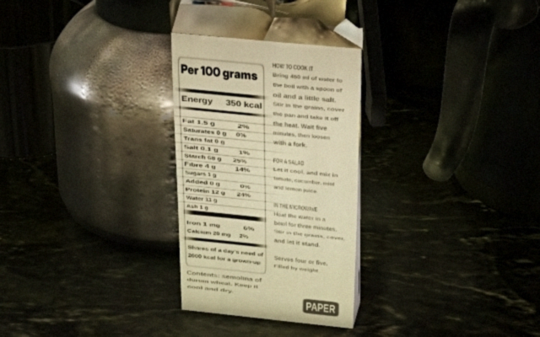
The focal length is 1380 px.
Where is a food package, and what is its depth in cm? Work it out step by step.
Position in the image: (283, 75)
Endpoints: (176, 164), (360, 164)
Apparent size = 360 - 176 = 184 px
Physical size ≈ 9.7 cm
Depth = focal length * physical size / apparent size = 1380 * 9.7 / 184 = 72.7 cm
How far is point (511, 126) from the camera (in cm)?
84.3
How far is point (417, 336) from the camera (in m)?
0.736
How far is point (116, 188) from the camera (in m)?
0.804
